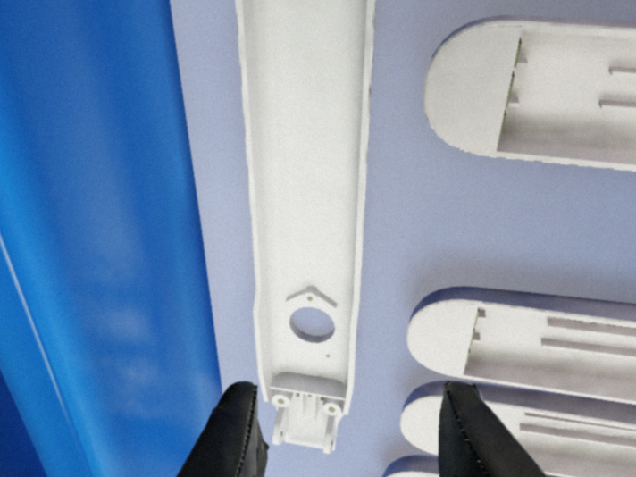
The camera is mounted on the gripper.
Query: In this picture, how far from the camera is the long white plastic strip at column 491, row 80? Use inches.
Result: 5 inches.
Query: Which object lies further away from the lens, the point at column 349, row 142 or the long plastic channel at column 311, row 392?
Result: The long plastic channel at column 311, row 392.
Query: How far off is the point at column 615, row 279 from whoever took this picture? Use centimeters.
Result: 16 centimeters.
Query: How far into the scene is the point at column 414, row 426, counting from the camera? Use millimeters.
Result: 186 millimeters.
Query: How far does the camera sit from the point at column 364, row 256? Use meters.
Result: 0.17 meters.
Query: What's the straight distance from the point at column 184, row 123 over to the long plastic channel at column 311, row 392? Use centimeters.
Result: 9 centimeters.
